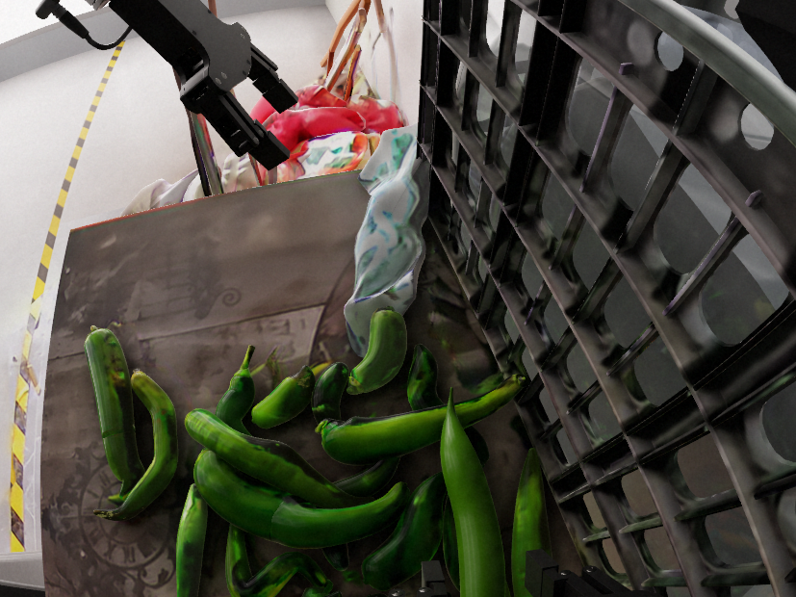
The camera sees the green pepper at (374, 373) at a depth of 11.7 inches.
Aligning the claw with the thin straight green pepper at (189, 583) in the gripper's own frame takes 6.0 inches left and 1.5 inches down.
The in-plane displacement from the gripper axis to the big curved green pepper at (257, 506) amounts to 4.4 inches left and 0.5 inches up.
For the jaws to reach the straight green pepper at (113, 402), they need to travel 8.7 inches left, 2.5 inches up and 3.7 inches forward.
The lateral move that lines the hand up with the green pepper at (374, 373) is 1.8 inches left.
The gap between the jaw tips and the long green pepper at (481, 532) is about 2.3 inches.
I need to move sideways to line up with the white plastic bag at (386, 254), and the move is 1.5 inches left.
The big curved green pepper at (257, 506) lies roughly 5.2 inches from the fingertips.
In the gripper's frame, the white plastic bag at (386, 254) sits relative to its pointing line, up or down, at 7.1 inches up.
